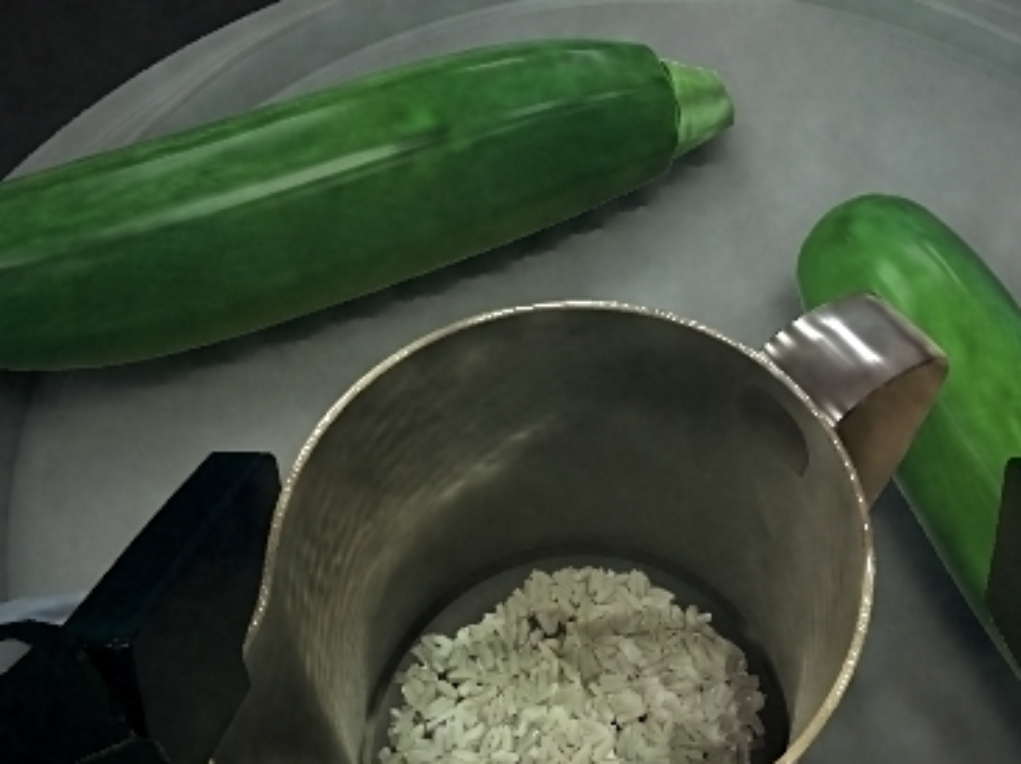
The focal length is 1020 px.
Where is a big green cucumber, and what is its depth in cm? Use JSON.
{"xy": [333, 218], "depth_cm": 21.3}
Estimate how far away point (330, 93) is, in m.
0.219
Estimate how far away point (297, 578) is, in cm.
12.3
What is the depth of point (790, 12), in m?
0.311
